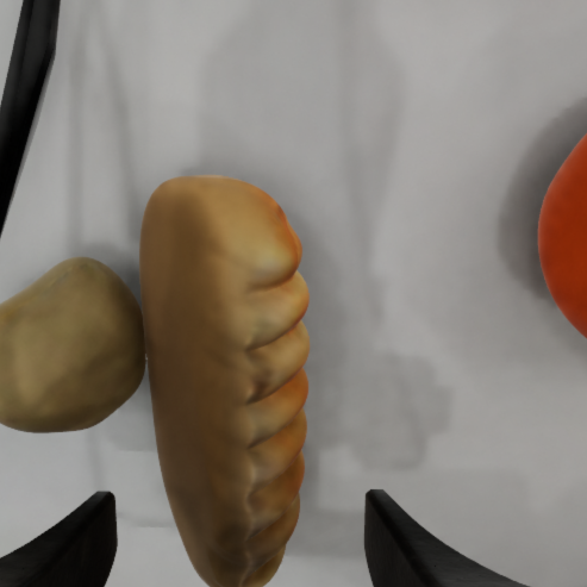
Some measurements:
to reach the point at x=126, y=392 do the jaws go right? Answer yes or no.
no
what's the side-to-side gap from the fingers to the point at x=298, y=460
1.9 centimeters right
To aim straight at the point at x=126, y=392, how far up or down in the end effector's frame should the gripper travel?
4.2 centimeters up
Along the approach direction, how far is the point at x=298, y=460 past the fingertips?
0.6 centimeters
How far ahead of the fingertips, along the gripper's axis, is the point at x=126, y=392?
0.8 centimeters
